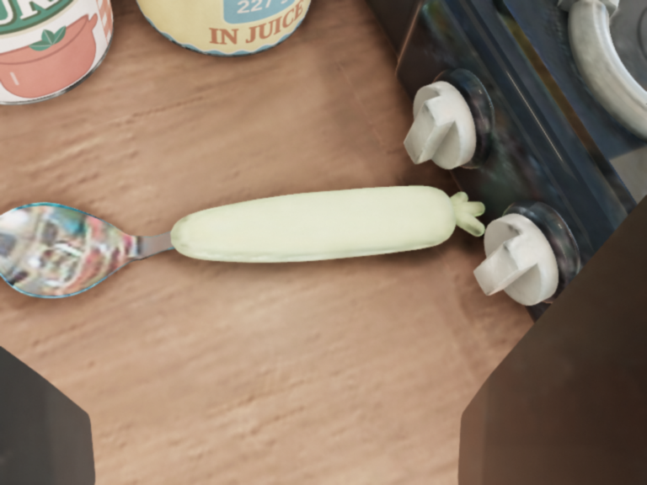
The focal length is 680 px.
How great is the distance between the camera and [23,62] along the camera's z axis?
0.668 ft

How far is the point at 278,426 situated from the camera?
195 millimetres

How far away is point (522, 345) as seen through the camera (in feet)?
0.23

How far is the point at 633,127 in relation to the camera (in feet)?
0.61

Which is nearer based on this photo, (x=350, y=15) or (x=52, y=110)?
(x=52, y=110)

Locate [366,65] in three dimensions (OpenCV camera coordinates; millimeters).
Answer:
(15, -64, 245)

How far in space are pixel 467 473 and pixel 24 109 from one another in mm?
190

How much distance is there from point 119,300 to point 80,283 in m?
0.01

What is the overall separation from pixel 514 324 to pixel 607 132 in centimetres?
6.5

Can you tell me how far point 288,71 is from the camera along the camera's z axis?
240mm

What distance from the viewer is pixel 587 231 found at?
0.598 ft

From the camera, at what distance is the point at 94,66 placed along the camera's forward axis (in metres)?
0.23

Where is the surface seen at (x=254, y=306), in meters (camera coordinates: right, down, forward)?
(-0.021, 0.020, 0.207)

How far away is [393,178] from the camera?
229mm

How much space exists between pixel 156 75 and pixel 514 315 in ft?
0.47

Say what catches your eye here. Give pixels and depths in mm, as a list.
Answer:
- spoon [350, 218]: 205 mm

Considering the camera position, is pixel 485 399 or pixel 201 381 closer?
pixel 485 399

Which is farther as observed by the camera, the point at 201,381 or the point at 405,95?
the point at 405,95
